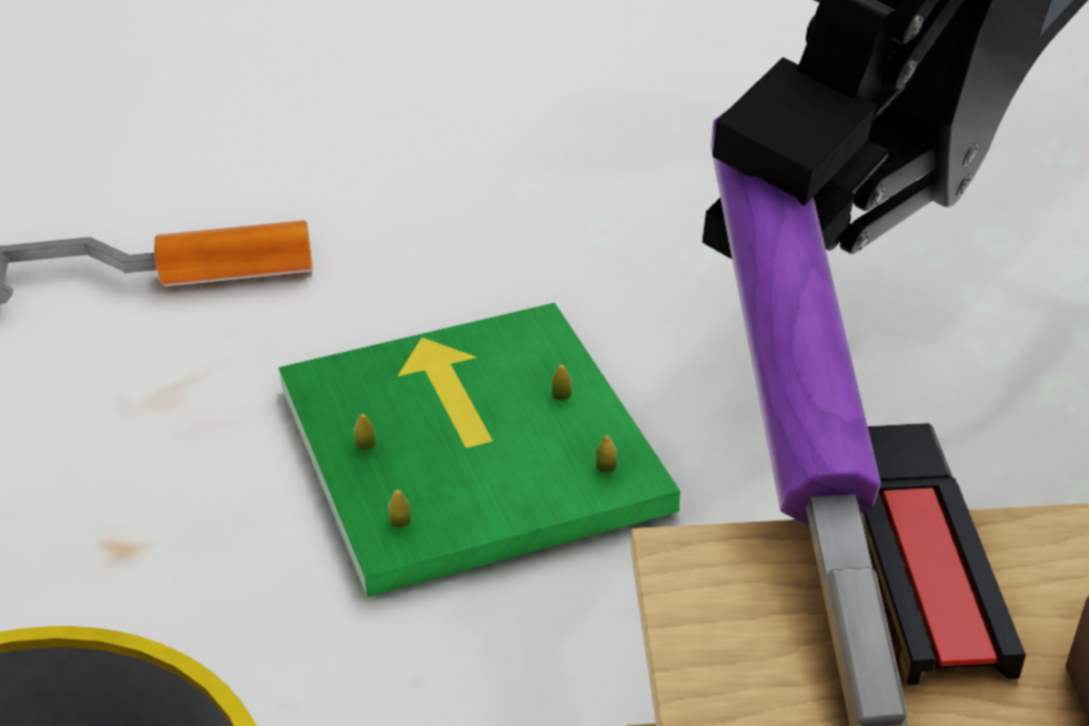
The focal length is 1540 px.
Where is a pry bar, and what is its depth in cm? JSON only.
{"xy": [833, 454], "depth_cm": 22.1}
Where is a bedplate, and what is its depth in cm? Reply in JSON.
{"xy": [521, 390], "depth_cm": 39.5}
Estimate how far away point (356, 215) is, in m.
0.475
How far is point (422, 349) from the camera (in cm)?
40.9
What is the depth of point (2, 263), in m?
0.445
